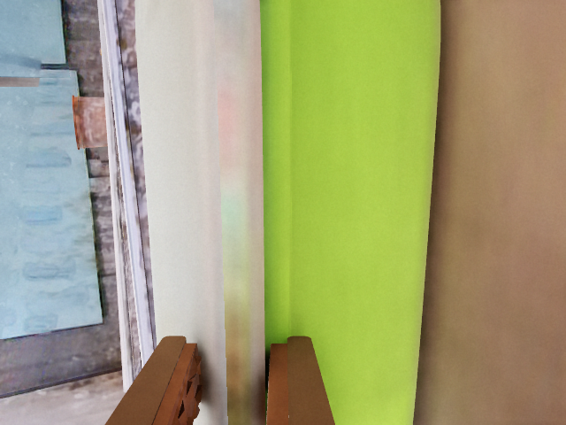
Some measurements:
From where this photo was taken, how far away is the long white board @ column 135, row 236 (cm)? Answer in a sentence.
In this image, the depth of the long white board @ column 135, row 236 is roughly 46.9cm.

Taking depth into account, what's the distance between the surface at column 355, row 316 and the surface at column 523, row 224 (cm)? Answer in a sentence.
The distance of the surface at column 355, row 316 from the surface at column 523, row 224 is about 3.6cm.

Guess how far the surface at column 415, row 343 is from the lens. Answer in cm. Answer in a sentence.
In this image, the depth of the surface at column 415, row 343 is roughly 10.8cm.

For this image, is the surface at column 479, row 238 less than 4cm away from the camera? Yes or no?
No.

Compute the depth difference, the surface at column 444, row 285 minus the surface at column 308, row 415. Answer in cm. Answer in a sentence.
The extra depth of the surface at column 444, row 285 over the surface at column 308, row 415 is 4.0cm.

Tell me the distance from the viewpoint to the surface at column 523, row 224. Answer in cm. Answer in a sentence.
In camera coordinates, the surface at column 523, row 224 has a depth of 8.3cm.

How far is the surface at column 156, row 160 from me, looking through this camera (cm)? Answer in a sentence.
The depth at the surface at column 156, row 160 is 11.4cm.

